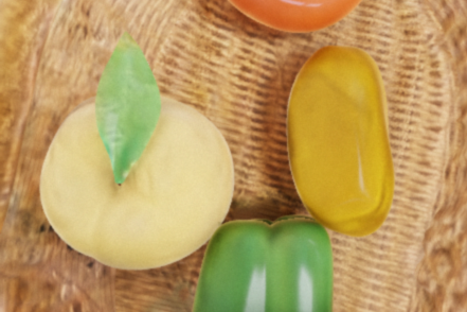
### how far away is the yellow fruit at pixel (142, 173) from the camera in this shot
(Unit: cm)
13.5 centimetres

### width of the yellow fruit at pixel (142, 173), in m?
0.076 metres

